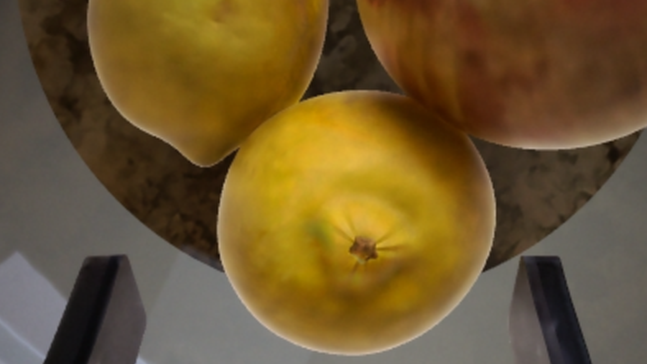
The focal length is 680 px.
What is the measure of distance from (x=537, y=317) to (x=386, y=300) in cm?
3.0

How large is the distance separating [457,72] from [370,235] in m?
0.035

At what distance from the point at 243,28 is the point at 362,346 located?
0.231 ft

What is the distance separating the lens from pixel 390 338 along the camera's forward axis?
14.1cm

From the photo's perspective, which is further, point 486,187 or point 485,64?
point 486,187

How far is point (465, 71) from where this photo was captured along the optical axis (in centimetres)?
12.4

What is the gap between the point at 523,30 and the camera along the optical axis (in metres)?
0.114

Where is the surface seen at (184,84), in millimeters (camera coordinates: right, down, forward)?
(-29, -20, 143)

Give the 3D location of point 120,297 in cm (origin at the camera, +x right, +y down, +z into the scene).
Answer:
(-3.8, 2.2, 12.9)

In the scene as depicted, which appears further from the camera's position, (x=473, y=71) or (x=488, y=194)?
(x=488, y=194)

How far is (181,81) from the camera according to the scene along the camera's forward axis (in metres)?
0.143

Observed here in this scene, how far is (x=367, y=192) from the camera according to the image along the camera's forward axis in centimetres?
13.3

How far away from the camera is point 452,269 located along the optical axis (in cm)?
13.7

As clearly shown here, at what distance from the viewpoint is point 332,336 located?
0.452ft

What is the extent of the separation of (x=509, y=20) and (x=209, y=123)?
0.069 meters

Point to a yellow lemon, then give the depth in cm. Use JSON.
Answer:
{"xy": [352, 238], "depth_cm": 12.7}

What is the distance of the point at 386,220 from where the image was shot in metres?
0.131
